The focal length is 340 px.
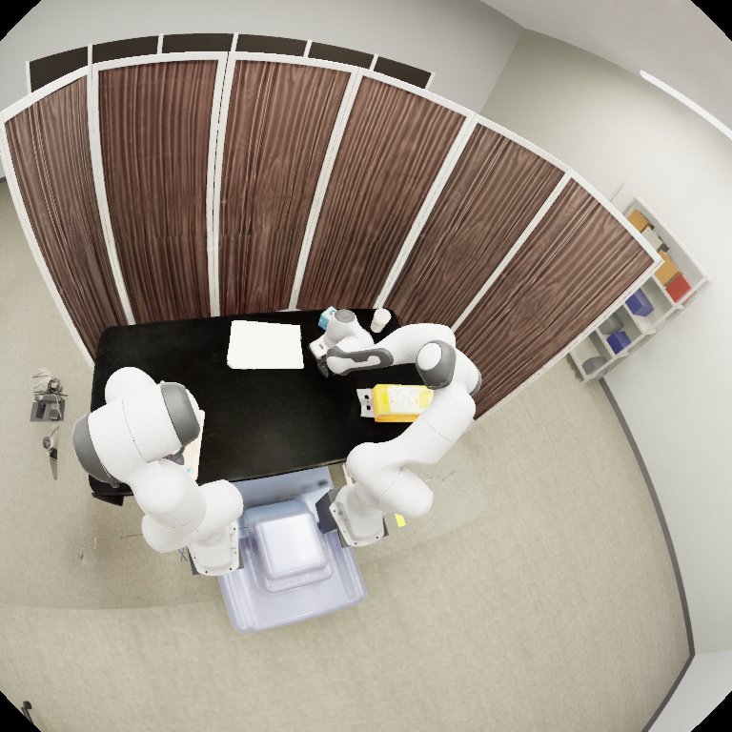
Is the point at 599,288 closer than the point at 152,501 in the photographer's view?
No

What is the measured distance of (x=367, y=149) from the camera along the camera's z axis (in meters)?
1.229

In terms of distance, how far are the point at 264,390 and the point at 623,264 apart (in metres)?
1.499

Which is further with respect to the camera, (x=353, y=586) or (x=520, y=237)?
(x=520, y=237)

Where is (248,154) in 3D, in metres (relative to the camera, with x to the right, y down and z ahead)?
(-0.472, -0.846, 1.112)

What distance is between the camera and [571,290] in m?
1.256

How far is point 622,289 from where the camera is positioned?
1.046 metres

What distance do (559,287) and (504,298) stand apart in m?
0.328

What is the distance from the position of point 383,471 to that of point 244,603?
92.2 cm

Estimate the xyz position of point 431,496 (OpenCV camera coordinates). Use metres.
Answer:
(0.167, 0.332, 0.807)

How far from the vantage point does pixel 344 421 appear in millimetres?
1273

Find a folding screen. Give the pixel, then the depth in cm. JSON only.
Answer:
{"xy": [295, 127], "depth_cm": 109.7}

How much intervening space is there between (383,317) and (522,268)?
2.353ft

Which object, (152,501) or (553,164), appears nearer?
(152,501)

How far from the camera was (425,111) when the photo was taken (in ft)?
3.388

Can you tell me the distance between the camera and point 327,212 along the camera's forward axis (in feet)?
4.972

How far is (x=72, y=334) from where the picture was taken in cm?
89.1

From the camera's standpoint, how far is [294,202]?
4.652 feet
